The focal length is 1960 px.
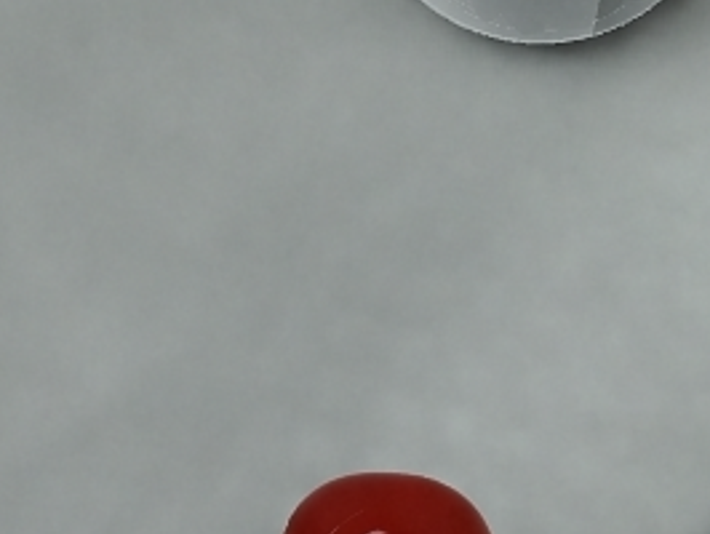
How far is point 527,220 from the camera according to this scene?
0.369m

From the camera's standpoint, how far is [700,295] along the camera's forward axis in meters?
0.364

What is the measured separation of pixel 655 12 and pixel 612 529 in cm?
9.9

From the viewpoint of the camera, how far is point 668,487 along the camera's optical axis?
14.09 inches

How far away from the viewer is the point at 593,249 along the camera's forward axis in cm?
36.7

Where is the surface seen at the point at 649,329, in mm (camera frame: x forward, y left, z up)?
(363, -55, -12)

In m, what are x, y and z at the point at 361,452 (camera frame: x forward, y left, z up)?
(0.364, -0.001, -0.034)

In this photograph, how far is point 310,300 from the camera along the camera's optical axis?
37.0 centimetres

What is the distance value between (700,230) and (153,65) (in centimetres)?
11.0

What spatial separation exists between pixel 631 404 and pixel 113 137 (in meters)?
0.111

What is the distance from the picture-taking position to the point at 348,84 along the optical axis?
377 millimetres

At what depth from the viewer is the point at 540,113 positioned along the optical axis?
14.67 inches

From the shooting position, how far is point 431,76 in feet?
1.234

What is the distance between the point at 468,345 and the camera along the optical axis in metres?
0.366

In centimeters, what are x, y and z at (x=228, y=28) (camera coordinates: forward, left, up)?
(38.1, 2.5, 4.6)
